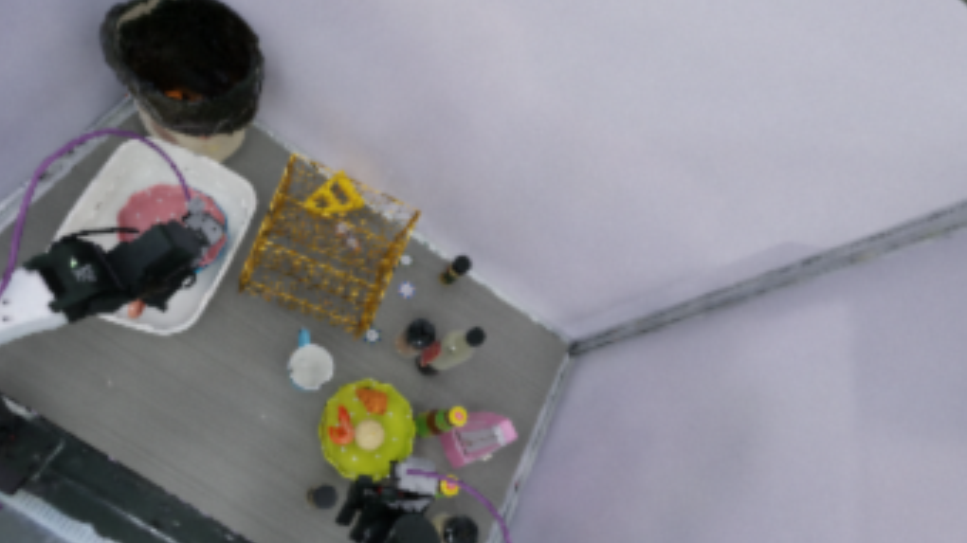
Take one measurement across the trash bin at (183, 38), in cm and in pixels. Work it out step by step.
True size ≈ 25.2 cm
Edge pixels: (136, 102), (252, 30)
Size in pixels = √((252 − 136)² + (102 − 30)²) = 137 px
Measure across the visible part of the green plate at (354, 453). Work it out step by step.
True size ≈ 18.9 cm
Edge pixels: (332, 463), (400, 395)
Size in pixels = √((400 − 332)² + (463 − 395)²) = 96 px
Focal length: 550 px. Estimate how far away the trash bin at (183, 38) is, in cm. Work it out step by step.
Depth = focal length × true size / size in pixels = 550 × 25.2 / 137 = 101.2 cm
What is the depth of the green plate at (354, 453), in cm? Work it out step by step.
Depth = focal length × true size / size in pixels = 550 × 18.9 / 96 = 108.3 cm
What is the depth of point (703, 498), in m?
0.783
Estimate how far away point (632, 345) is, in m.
1.201
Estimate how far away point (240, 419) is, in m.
1.043
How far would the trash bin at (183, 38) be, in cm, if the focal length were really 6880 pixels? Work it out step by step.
Depth = focal length × true size / size in pixels = 6880 × 25.2 / 137 = 1265.5 cm
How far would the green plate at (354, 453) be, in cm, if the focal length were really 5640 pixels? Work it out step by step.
Depth = focal length × true size / size in pixels = 5640 × 18.9 / 96 = 1110.4 cm
